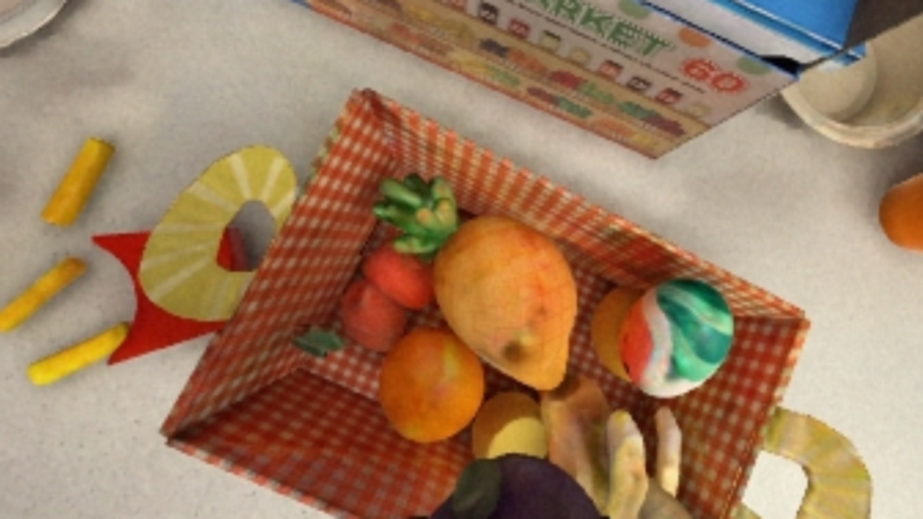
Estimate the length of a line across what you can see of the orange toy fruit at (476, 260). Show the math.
True size ≈ 14.0 cm
Edges: (394, 178), (568, 352)
Size in the image = √((568 - 394)² + (352 - 178)²) = 246 px
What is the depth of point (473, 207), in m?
0.33
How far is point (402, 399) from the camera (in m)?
0.26
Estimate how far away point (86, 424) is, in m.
0.30
